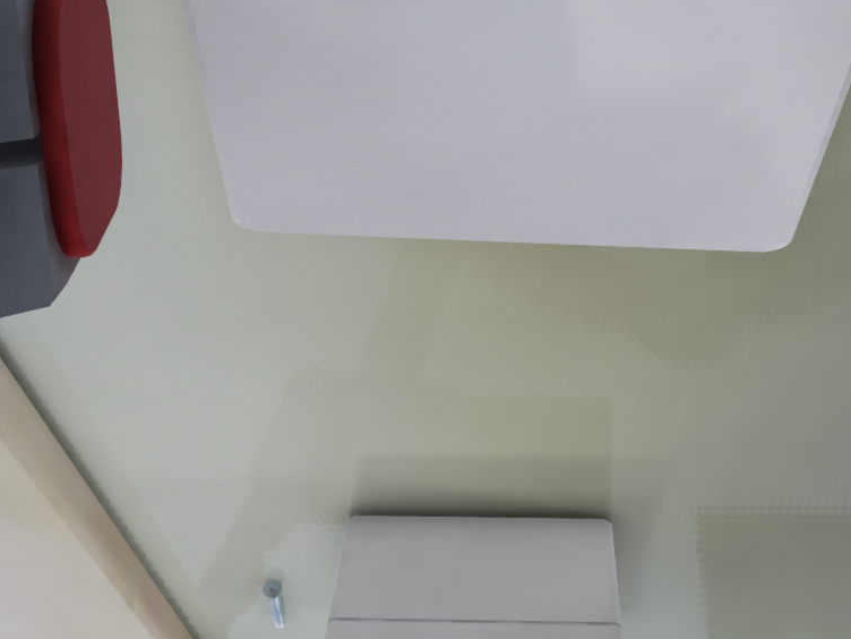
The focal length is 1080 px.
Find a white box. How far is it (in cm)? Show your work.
Location: (478, 631)
Edge pixels: (326, 627), (622, 631)
Apparent size = sqrt((622 - 326)^2 + (631 - 627)^2) = 296 px
Physical size: about 8.5 cm
Depth = focal length * physical size / apparent size = 1080 * 8.5 / 296 = 31.0 cm
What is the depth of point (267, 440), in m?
0.303
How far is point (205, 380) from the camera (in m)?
0.280
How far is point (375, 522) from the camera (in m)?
0.334
